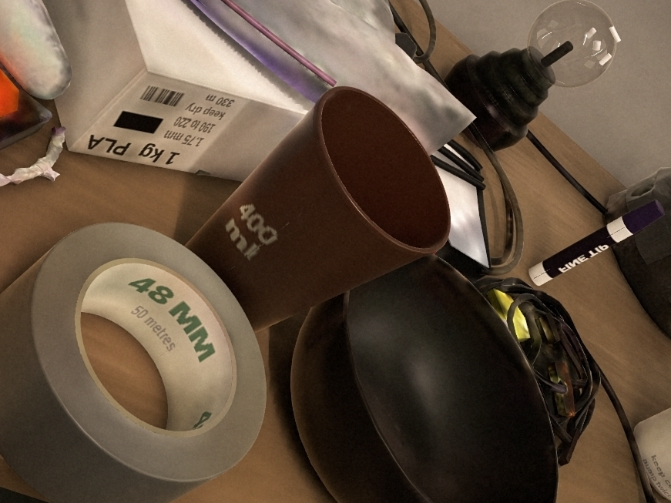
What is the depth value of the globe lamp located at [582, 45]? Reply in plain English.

About 30 inches from the camera.

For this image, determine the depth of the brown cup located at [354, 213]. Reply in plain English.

It's roughly 15 inches from the lens.

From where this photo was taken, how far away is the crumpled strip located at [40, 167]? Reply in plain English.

Somewhere near 17 inches.

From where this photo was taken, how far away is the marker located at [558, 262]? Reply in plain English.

I'd estimate 30 inches.

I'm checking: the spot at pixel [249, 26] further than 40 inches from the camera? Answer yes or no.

no

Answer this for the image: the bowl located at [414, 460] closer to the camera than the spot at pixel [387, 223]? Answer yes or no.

no

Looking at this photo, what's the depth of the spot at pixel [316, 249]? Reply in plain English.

Somewhere near 16 inches.

